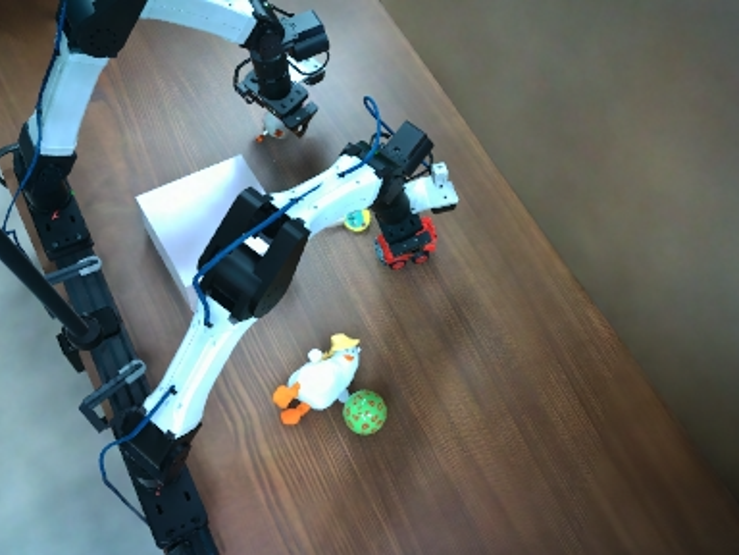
depth at pixel (455, 399): 117 centimeters
viewer distance to pixel (664, 199): 102 centimeters
the green ball at pixel (356, 415) depth from viewpoint: 108 centimeters
